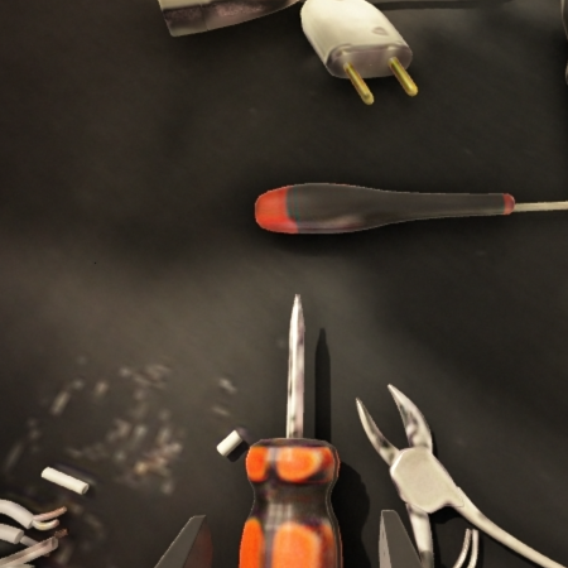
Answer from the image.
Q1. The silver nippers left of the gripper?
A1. no

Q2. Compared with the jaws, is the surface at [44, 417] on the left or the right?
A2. Left!

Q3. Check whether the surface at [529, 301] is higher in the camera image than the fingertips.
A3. Yes.

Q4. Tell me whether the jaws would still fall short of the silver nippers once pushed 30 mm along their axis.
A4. no

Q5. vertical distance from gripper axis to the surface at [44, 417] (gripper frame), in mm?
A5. I'd say 3 mm up.

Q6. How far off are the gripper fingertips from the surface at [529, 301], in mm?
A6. 96 mm in a straight line.

